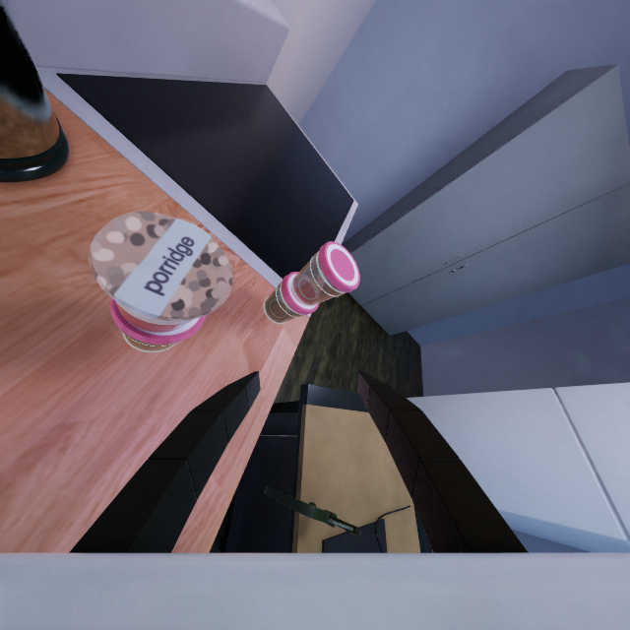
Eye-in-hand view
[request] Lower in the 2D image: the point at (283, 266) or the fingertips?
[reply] the fingertips
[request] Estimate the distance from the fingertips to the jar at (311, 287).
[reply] 18.3 centimetres
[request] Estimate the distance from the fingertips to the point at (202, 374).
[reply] 21.8 centimetres
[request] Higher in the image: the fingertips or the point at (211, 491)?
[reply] the fingertips
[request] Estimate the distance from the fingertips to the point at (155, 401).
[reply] 22.6 centimetres
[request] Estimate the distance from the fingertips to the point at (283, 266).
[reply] 37.6 centimetres
